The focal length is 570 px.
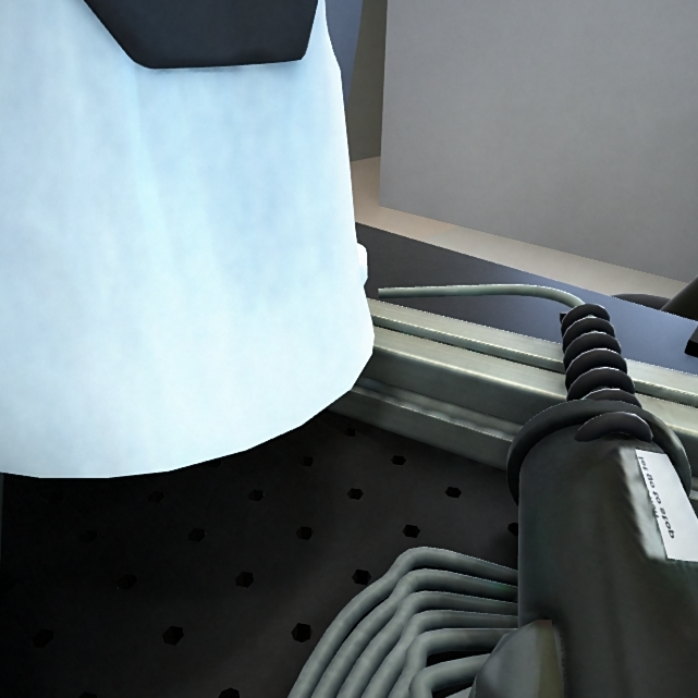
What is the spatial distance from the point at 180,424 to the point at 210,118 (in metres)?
0.07

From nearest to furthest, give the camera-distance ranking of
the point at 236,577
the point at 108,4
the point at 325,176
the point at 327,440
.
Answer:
the point at 108,4 < the point at 325,176 < the point at 236,577 < the point at 327,440

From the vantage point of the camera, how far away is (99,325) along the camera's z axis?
12.1 cm

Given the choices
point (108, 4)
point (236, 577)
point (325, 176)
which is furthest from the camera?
point (236, 577)

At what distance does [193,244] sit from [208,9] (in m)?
0.04

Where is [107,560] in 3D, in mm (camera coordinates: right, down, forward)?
(-76, 67, 177)

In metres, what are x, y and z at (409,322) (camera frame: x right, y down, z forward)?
(0.026, -0.011, 0.240)

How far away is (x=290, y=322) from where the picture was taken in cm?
14.2

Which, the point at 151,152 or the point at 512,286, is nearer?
the point at 151,152

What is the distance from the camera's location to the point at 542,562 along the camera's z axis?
132 mm

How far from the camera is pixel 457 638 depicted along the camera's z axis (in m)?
0.14

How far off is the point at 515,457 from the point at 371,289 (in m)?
0.23

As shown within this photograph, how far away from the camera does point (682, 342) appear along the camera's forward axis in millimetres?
334

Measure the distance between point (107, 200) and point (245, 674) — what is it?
121mm

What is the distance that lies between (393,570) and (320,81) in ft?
0.44

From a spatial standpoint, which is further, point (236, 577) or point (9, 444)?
point (236, 577)

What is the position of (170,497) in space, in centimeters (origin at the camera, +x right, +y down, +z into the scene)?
(-6.4, 5.3, 20.1)

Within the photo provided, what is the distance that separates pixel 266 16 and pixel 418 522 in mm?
155

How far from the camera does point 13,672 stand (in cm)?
14.5

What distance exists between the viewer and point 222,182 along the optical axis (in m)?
0.12

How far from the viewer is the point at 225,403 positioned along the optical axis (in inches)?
5.34

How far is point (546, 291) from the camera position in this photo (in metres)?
0.24

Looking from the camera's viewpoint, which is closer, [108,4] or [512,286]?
[108,4]
